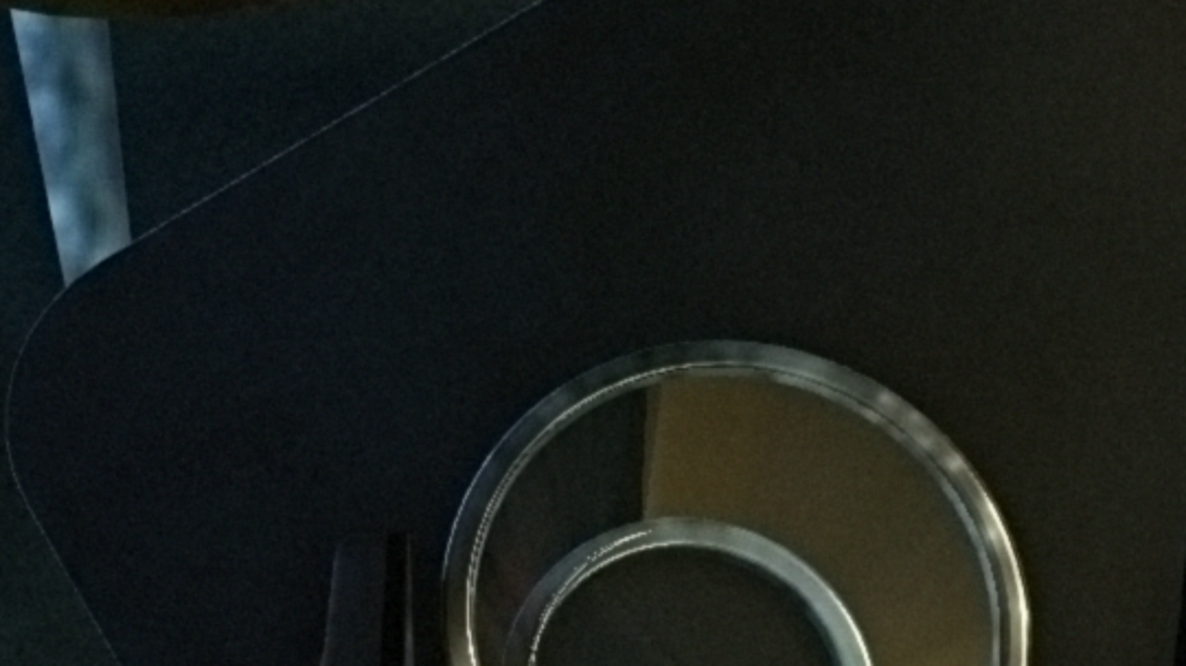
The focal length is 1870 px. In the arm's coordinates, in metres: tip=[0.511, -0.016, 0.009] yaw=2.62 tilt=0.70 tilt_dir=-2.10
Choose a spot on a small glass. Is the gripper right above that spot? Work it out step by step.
Small glass: at (792, 542)
Where the gripper would land: (752, 647)
Offset right in the picture ≈ 0.004 m
Offset up in the picture ≈ 0.011 m
Picture right, in the arm's axes = (cos(yaw), sin(yaw)) = (cos(2.62), sin(2.62)) = (-0.867, 0.498)
Picture up, in the arm's axes = (-sin(yaw), cos(yaw)) = (-0.498, -0.867)
Move = offset right × picture right + offset up × picture up = 0.004 × (-0.867, 0.498) + 0.011 × (-0.498, -0.867) = (-0.009, -0.008) m
Target = tip + move = (0.511, -0.016) + (-0.009, -0.008) = (0.502, -0.024) m
Length of the move = √((-0.009)² + (-0.008)²) = 0.012 m
Lined up (within 0.02 m)? 0.012 < 0.02, so yes
